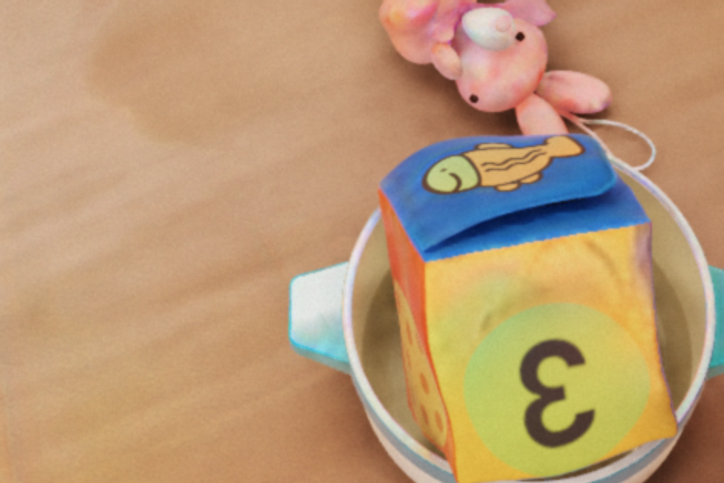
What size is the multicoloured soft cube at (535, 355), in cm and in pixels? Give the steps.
True size ≈ 11.3 cm
Opposite edges: (504, 136), (553, 476)
Apparent size = √((553 - 504)² + (476 - 136)²) = 344 px
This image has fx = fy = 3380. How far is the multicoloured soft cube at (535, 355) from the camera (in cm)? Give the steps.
Depth = focal length · true size / apparent size = 3380 · 11.3 / 344 = 111.0 cm
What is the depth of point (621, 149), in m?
1.200
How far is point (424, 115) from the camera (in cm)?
120.4
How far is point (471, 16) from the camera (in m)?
1.182
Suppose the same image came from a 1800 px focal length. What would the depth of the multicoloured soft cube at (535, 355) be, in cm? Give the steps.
Depth = focal length · true size / apparent size = 1800 · 11.3 / 344 = 59.1 cm
